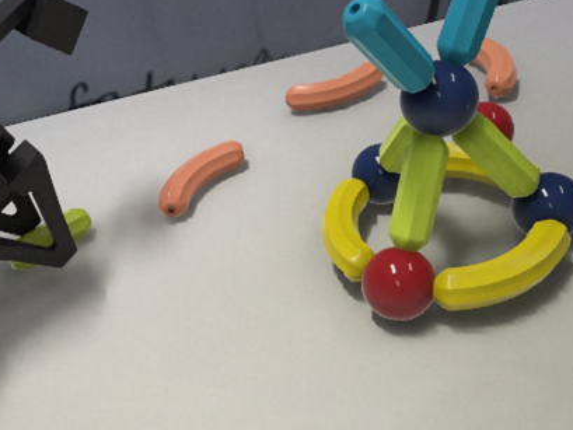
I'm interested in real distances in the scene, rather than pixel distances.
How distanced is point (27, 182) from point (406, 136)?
18.9cm

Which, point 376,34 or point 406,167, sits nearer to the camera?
point 376,34

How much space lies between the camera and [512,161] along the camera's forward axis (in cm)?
33.6

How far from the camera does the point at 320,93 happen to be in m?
0.498

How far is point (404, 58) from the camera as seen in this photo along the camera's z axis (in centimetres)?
28.9

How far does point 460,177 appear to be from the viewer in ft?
1.321

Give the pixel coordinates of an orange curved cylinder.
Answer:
(175, 192)

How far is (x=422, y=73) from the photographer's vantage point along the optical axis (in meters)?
0.299

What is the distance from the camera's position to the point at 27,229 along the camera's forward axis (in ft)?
1.389

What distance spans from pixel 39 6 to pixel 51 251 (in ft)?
0.429

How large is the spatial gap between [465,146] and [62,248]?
223 mm

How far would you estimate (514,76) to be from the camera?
480mm

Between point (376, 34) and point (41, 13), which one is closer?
point (376, 34)

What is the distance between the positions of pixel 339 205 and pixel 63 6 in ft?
0.566

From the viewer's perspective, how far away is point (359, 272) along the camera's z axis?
0.341 metres

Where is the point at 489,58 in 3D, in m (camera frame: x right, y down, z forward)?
(0.141, -0.109, 0.496)

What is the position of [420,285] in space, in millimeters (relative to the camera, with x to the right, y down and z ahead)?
(61, 32, 318)

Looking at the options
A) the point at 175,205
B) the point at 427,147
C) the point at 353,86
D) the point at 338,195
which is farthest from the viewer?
the point at 353,86
